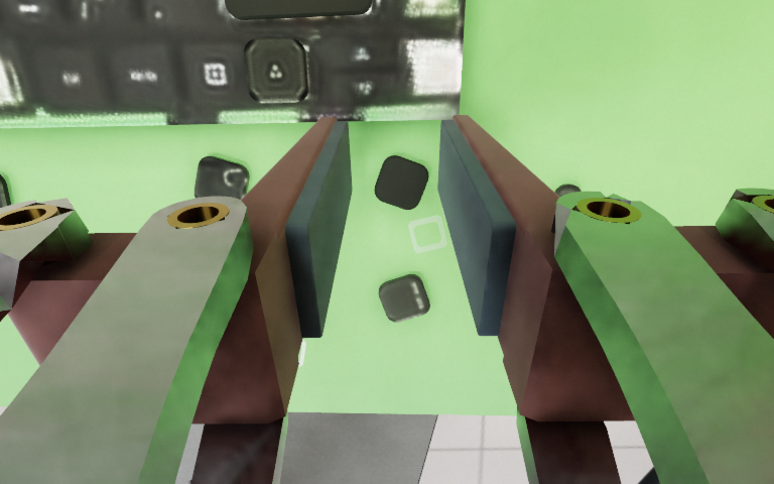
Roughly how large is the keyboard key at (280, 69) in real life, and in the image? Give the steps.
Actual size ≈ 1.7 cm
Edge pixels: (246, 71), (307, 69)
Size in the image = √((307 − 246)² + (71 − 69)²) = 61 px
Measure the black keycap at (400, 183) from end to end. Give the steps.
Actual size ≈ 1.5 cm
Edge pixels: (393, 205), (409, 159)
Size in the image = √((409 − 393)² + (205 − 159)²) = 49 px
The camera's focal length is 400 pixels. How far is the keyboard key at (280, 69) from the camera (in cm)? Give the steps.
Distance from the camera = focal length × actual size ÷ size in the image = 400 × 1.7 ÷ 61 = 11.1 cm
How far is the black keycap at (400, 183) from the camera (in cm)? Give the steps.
Distance from the camera = focal length × actual size ÷ size in the image = 400 × 1.5 ÷ 49 = 12.2 cm
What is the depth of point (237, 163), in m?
0.125
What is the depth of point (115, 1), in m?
0.109
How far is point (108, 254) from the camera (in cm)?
4.4
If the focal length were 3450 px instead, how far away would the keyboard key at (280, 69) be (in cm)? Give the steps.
Distance from the camera = focal length × actual size ÷ size in the image = 3450 × 1.7 ÷ 61 = 96.1 cm
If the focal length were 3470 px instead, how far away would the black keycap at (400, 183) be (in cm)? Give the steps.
Distance from the camera = focal length × actual size ÷ size in the image = 3470 × 1.5 ÷ 49 = 106.2 cm
